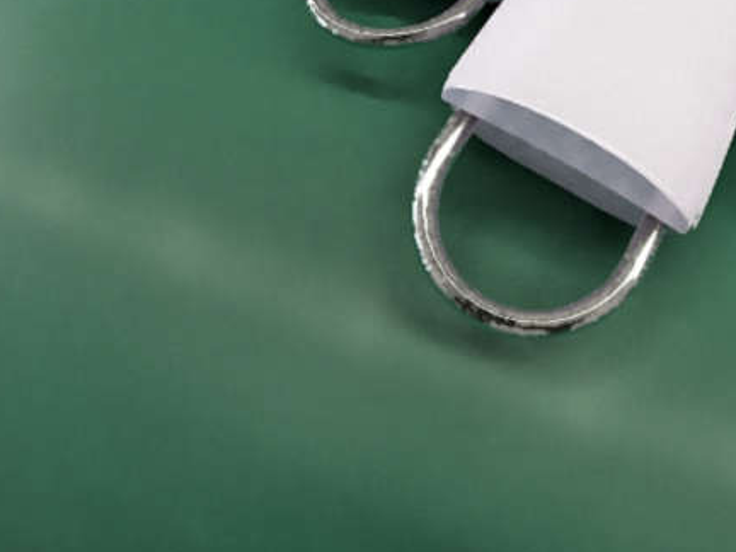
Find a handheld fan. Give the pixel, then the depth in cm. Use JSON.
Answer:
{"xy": [661, 5], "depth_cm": 5.0}

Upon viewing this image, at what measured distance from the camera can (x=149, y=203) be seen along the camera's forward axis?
8.1cm

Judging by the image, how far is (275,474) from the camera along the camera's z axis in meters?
0.065

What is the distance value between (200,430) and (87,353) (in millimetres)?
25

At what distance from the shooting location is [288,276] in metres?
0.074

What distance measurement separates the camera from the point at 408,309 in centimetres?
7.1

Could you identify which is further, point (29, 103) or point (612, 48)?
point (29, 103)

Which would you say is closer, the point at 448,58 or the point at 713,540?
the point at 713,540

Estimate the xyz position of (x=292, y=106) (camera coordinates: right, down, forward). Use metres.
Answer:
(-0.013, -0.030, 0.084)

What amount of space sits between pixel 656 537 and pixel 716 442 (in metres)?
0.017

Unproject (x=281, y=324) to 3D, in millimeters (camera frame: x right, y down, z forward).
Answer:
(-12, 7, 72)

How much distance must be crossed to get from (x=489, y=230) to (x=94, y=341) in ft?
0.215

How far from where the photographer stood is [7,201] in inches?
3.39

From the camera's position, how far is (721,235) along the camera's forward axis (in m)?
0.069

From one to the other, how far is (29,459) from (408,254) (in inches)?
2.88

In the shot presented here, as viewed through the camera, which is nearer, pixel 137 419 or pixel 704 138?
pixel 704 138

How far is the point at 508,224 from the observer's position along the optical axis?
0.073 m

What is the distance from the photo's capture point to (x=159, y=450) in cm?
6.8
